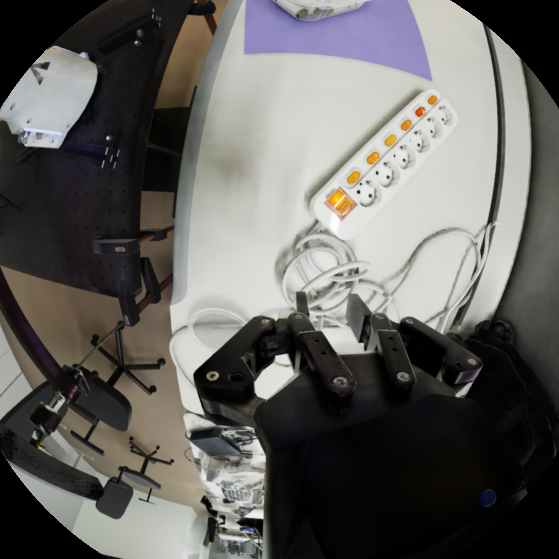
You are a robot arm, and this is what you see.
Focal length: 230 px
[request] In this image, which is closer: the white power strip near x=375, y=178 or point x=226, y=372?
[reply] point x=226, y=372
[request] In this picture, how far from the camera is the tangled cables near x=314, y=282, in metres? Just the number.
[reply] 0.267
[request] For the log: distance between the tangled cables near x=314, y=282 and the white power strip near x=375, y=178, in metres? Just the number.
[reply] 0.166
